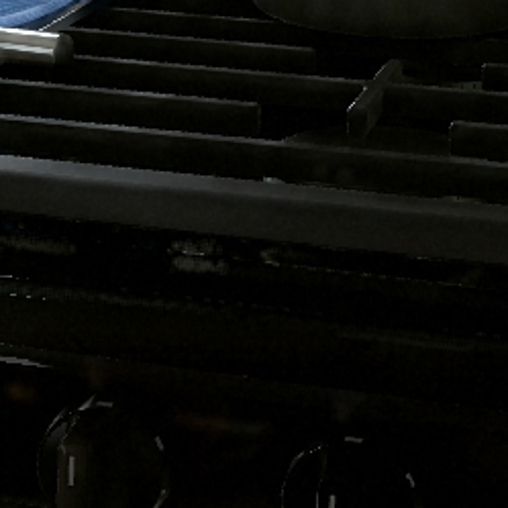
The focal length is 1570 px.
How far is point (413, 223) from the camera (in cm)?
55.7
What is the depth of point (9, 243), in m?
0.619
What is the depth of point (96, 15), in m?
0.845
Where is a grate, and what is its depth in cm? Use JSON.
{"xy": [151, 29], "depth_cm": 84.5}
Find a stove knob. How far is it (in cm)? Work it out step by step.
Location: (374, 470)
Endpoints: (282, 488), (424, 488)
Size in pixels = 424 - 282 = 142 px
Real size ≈ 5.2 cm
Depth = focal length × real size / size in pixels = 1570 × 5.2 / 142 = 57.5 cm
